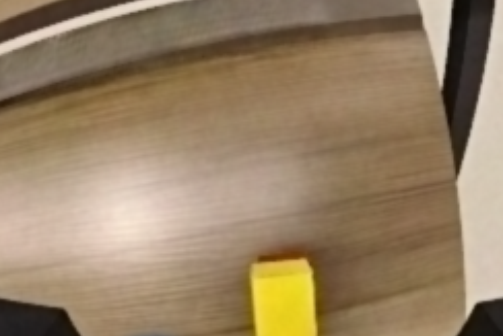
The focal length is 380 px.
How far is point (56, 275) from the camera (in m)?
0.231
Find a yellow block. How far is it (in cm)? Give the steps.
Location: (293, 295)
Edges: (253, 320), (315, 317)
Span in pixels = sqrt((315 - 253)^2 + (320 - 317)^2) = 62 px
True span: about 3.0 cm
Distance = focal length * true span / span in pixels = 380 * 3.0 / 62 = 18.4 cm
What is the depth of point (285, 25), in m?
0.232
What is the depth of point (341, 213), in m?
0.232
